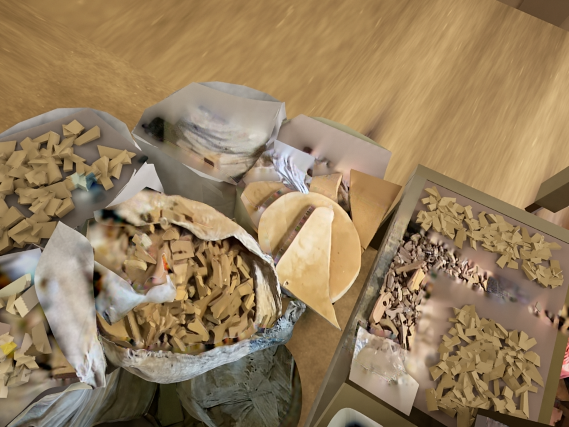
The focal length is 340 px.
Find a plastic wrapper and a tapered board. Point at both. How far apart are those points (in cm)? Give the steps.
Plastic wrapper: at (370, 363), depth ≈ 61.7 cm
Tapered board: at (371, 192), depth ≈ 78.0 cm
Offset in the image plane ≈ 32.2 cm
Depth offset = 78.0 − 61.7 = 16.3 cm
Straight-line distance = √(offset in the image plane² + depth offset²) = √(32.2² + 16.3²) = 36.1 cm
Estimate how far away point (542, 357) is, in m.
0.640
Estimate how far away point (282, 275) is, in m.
0.660
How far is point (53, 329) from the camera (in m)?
0.460
